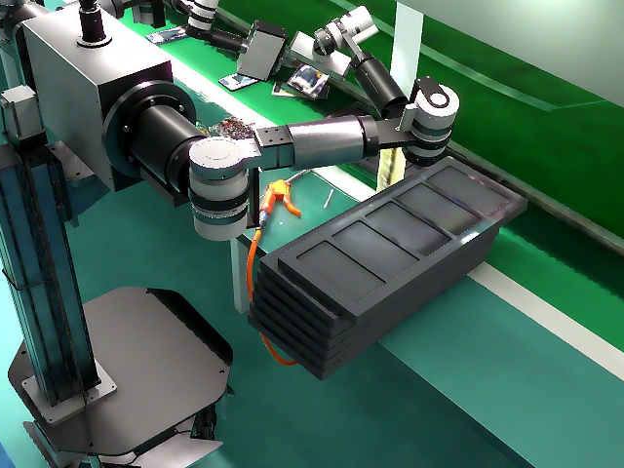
The long white strip at x=558, y=320 lies at roughly 1.88 m from the camera.
As far as I can tell, the phones at x=314, y=81 are 2.21 m from the camera.
The distance from the spot at pixel x=613, y=258 to the long white strip at x=558, y=320 is 0.29 m.
Taking the spot at pixel x=66, y=444 as the reference, the spot at pixel x=183, y=71 is farther away by 0.54 m.
Along the camera's viewing axis, the spot at pixel x=86, y=299 is 2.99 m out.
The distance separating the phones at x=314, y=81 and the spot at pixel x=251, y=244 is roughly 0.45 m.
The nearer to the camera, of the spot at pixel x=605, y=419 and the spot at pixel x=597, y=174, is the spot at pixel x=605, y=419.
Looking through the camera, the spot at pixel x=251, y=244 is about 2.08 m away.
